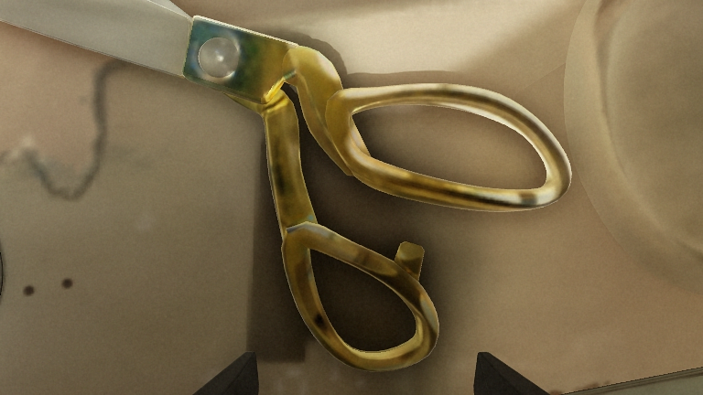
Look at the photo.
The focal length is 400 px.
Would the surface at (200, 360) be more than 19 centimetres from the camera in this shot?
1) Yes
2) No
2
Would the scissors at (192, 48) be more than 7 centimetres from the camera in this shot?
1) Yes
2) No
1
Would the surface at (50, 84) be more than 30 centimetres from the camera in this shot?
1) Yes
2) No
2
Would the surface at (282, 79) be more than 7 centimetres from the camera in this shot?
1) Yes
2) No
1
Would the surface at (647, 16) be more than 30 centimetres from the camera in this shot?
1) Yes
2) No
2
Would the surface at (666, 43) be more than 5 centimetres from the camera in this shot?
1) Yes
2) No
1
